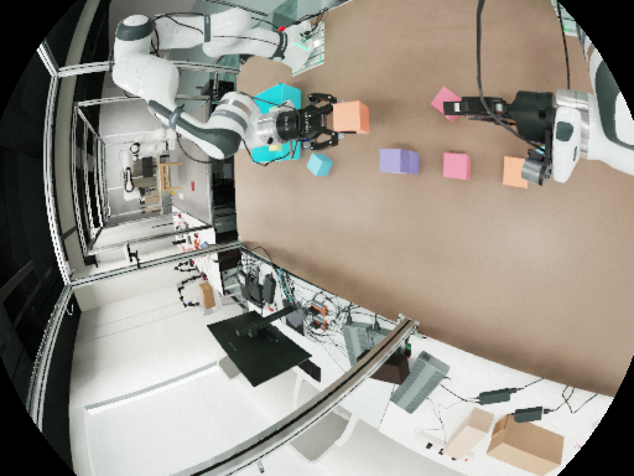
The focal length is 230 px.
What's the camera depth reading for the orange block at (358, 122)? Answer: around 41.2 centimeters
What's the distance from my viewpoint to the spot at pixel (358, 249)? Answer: around 80.5 centimeters
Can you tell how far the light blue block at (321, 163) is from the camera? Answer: around 76.9 centimeters
